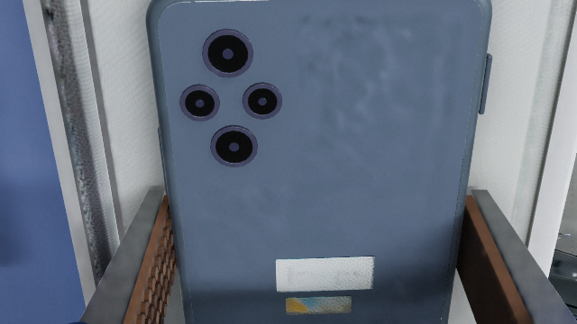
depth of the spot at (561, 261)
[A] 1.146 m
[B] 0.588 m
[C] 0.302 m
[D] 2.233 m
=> [C]
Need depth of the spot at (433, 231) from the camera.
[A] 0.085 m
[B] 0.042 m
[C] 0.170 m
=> [C]
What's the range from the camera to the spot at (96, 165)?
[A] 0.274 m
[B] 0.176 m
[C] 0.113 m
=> [B]
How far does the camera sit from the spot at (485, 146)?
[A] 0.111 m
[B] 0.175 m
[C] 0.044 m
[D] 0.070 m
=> [B]
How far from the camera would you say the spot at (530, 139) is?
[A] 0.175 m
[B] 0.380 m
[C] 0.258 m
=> [A]
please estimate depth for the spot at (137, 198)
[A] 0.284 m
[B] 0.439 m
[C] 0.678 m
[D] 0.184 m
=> [D]
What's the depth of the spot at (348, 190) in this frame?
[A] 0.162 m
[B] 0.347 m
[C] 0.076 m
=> [A]
